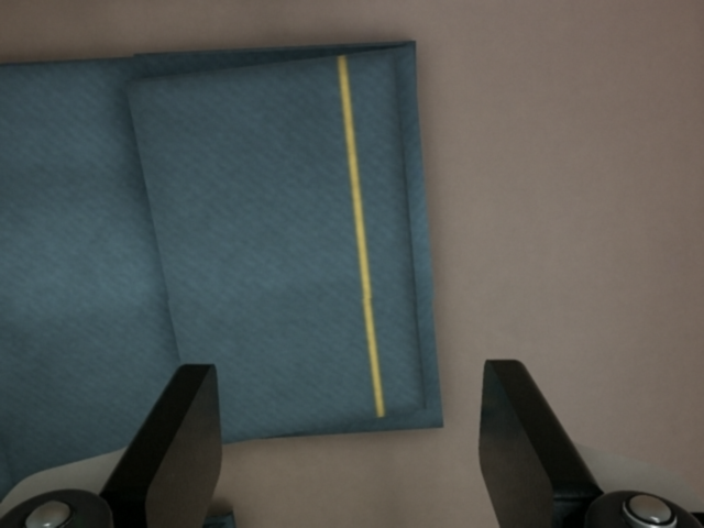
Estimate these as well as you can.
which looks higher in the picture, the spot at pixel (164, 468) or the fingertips the fingertips
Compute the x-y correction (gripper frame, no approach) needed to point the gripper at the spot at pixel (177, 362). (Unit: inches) 2.4 inches left; 1.5 inches down
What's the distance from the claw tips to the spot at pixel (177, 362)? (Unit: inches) 4.7 inches
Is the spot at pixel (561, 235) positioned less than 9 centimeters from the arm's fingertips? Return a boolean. false
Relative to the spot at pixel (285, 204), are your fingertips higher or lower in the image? lower
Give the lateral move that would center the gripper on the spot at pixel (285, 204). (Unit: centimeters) 2.1 centimeters left
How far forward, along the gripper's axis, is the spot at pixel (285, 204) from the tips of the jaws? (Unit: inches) 3.5 inches
